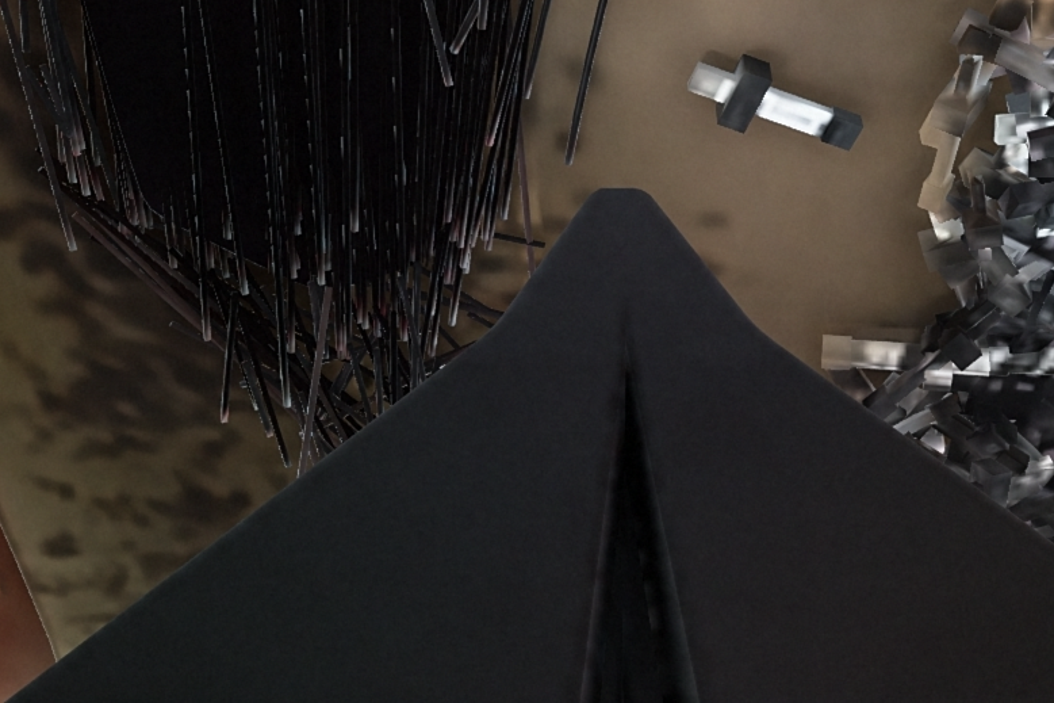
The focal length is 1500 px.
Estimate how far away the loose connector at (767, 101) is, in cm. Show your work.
Physical span ≈ 2.0 cm
Edges: (691, 74), (858, 135)
Span in the image = √((858 - 691)² + (135 - 74)²) = 178 px
Distance = focal length · physical span / span in the image = 1500 · 2.0 / 178 = 16.9 cm
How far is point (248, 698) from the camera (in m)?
0.048
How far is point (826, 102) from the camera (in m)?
0.166
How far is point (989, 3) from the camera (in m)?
0.159
